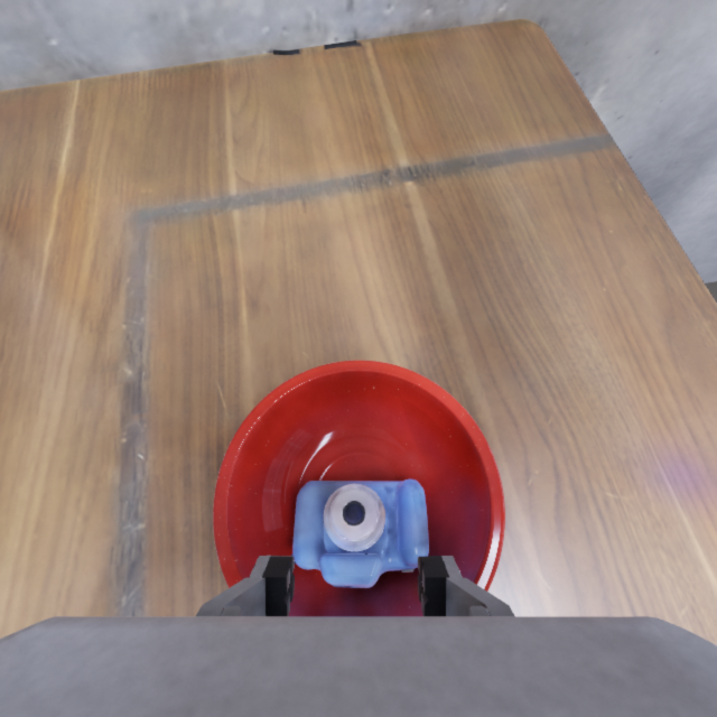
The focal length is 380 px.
Prompt: From the camera, how far is the surface at (38, 106) in cm? Tell me briefly.
Response: Maybe 42.6 centimetres.

Prompt: What's the depth of the surface at (286, 371) in this frame in cm? Tell me briefly.
Response: Around 29.9 centimetres.

Prompt: Which is farther from the spot the photo was taken from, the surface at (587, 22) or the surface at (166, 419)? Tell me briefly.
Response: Probably the surface at (587, 22).

